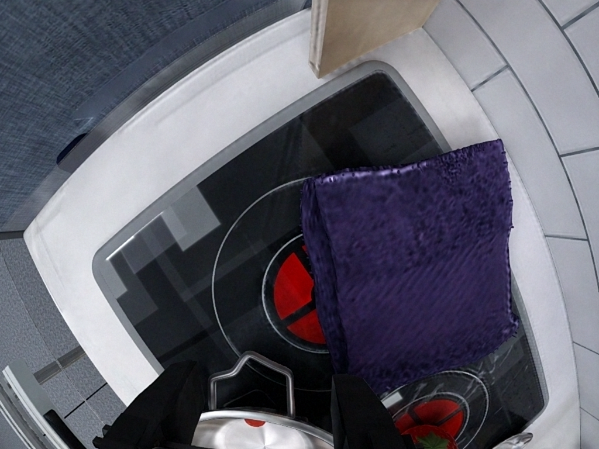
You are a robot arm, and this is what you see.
Between point (123, 160) and point (556, 73), the more distant from the lens is point (123, 160).
Point (481, 14) is at a depth of 9.0 centimetres.
Seen from the camera, the purple cloth seen at (443, 242) lies at a depth of 11.7 centimetres.
As the crow flies, the purple cloth seen at (443, 242) to point (296, 318) is 7.5 centimetres.
The estimated depth of point (378, 343) from the camera is 11.8 centimetres.
The segment joining point (123, 160) and point (378, 343) has a length of 15.5 centimetres.
Point (296, 318) has a depth from the camera of 13.2 centimetres.
A string stretched from point (76, 318) to point (151, 129) would measure 12.2 centimetres.
